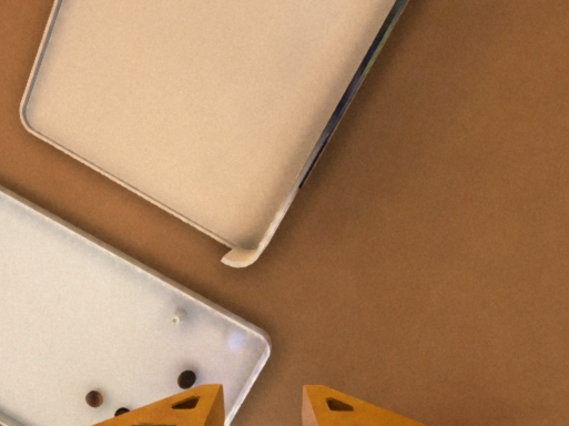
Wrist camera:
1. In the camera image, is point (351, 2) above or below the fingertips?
above
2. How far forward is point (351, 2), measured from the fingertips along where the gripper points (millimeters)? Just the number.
84
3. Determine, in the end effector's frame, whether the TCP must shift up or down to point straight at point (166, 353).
down
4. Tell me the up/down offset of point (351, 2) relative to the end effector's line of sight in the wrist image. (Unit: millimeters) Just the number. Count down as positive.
-99
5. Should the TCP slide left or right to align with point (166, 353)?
left
